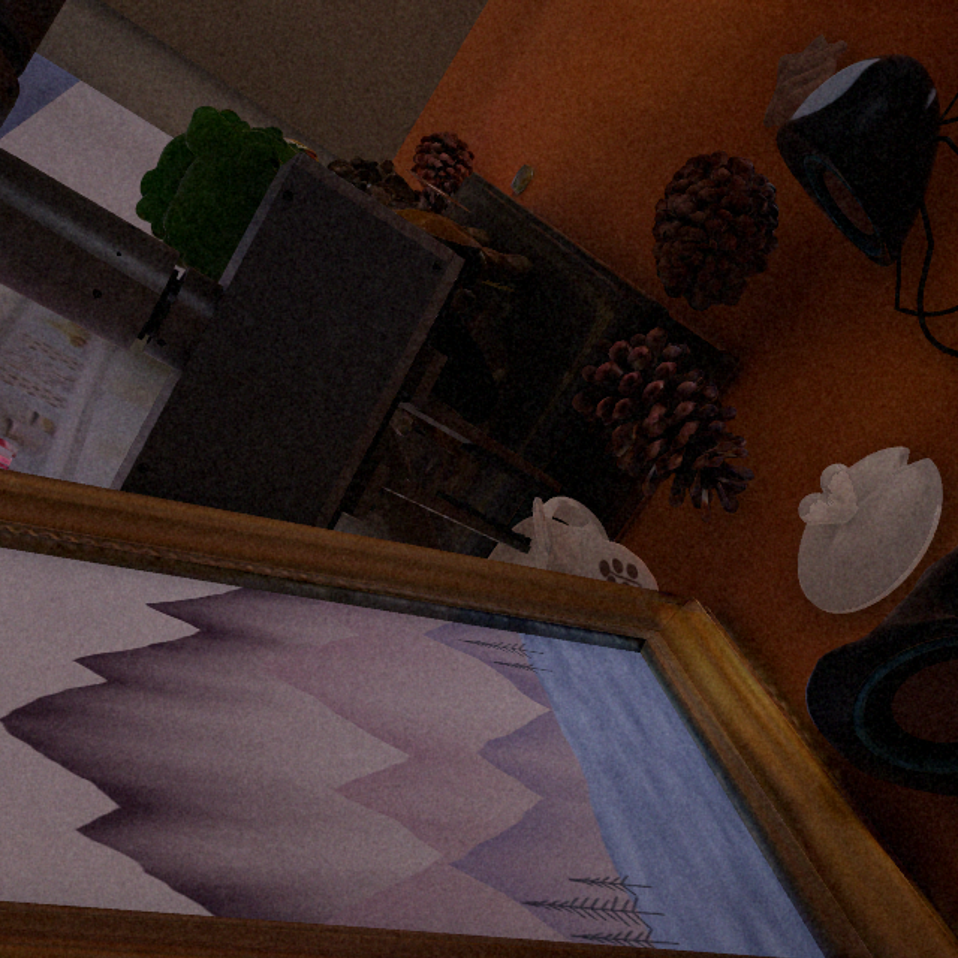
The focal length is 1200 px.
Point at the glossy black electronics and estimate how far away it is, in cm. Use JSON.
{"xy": [853, 154], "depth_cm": 52.6}
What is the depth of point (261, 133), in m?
0.81
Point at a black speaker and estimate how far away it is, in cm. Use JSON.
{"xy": [945, 692], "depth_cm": 35.0}
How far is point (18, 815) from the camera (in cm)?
30.2
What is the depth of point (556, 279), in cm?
75.4
